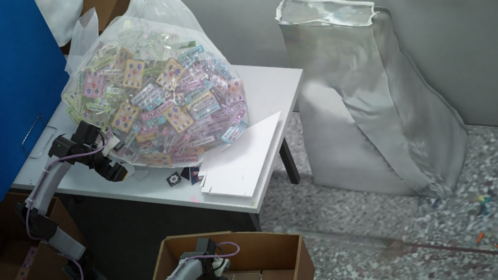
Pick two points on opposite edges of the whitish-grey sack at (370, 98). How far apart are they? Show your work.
Real span: about 50.4 cm
Endpoints: (299, 115), (428, 85)
Apparent span = sqrt((428 - 299)^2 + (115 - 85)^2) = 132 px
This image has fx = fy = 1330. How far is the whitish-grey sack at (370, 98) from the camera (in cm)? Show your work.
Depth = focal length * real span / apparent span = 1330 * 50.4 / 132 = 507.8 cm
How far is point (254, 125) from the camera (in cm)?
455.2
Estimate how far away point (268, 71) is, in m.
4.743
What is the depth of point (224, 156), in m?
4.502
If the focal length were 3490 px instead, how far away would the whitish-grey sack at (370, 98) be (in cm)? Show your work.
Depth = focal length * real span / apparent span = 3490 * 50.4 / 132 = 1332.5 cm
